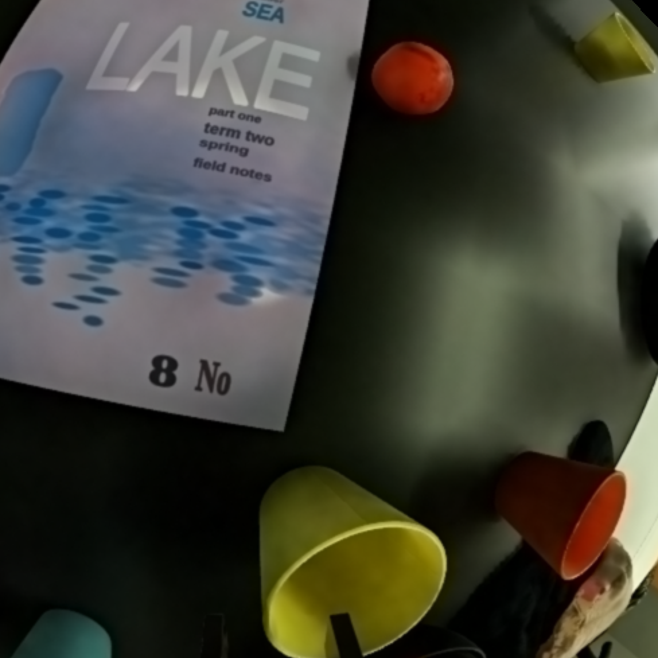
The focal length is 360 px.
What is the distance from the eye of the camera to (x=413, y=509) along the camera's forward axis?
0.212 meters

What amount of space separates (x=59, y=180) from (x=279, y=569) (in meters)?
0.194

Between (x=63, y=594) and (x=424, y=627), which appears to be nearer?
(x=63, y=594)

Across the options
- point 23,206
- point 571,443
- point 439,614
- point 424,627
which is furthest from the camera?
point 571,443

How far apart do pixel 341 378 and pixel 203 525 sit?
11.1 centimetres

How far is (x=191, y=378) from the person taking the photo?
15.4cm

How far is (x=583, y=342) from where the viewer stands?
26.6 centimetres

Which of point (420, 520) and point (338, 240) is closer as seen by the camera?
point (338, 240)

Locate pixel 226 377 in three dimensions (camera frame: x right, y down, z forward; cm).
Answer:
(-4.6, 2.2, 15.9)

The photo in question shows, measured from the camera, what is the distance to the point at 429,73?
6.25 inches

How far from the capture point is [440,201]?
21.1 centimetres

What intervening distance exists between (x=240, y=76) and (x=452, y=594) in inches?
15.28

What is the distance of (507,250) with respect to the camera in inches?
9.06

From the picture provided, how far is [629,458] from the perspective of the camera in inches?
12.21

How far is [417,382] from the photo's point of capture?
0.208m

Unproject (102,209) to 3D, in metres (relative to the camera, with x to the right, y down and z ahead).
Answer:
(-0.100, -0.059, 0.138)

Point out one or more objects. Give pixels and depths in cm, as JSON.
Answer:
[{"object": "small red fruit", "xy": [401, 67], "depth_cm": 16.1}, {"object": "yellow cup", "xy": [382, 595], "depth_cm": 14.0}, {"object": "orange-red cup", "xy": [581, 526], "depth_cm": 20.0}]

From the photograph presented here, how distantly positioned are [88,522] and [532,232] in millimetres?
349
